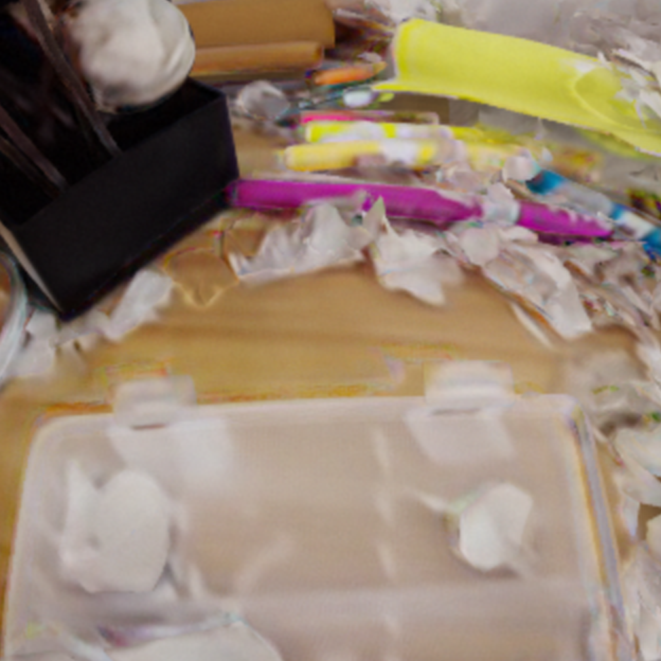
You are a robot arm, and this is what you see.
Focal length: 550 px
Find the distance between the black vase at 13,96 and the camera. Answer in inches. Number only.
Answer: 5.8
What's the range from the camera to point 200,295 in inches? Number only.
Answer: 6.9
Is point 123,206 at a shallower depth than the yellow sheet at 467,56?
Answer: yes
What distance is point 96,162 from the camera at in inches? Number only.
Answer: 7.2
